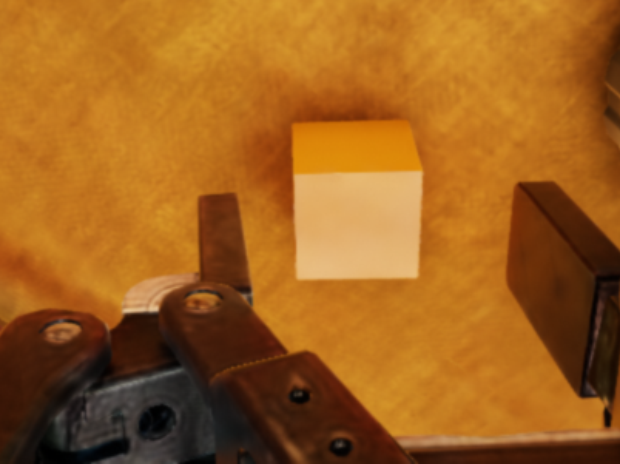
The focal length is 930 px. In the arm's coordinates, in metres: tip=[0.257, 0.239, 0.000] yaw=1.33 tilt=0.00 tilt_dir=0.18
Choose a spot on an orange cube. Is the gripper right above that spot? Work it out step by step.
Orange cube: at (350, 227)
Where the gripper would land: (354, 202)
Offset right in the picture ~ -0.001 m
Offset up in the picture ~ -0.006 m
Picture right, in the arm's axes = (cos(yaw), sin(yaw)) = (cos(1.33), sin(1.33)) = (0.238, 0.971)
Picture up, in the arm's axes = (-sin(yaw), cos(yaw)) = (-0.971, 0.238)
Move = offset right * picture right + offset up * picture up = -0.001 * (0.238, 0.971) + (-0.006) * (-0.971, 0.238) = (0.006, -0.002) m
Target = tip + move = (0.257, 0.239) + (0.006, -0.002) = (0.263, 0.237) m
Distance to move = sqrt(0.006**2 + (-0.002)**2) = 0.006 m
Lined up (within 0.02 m)? 0.006 < 0.02, so yes
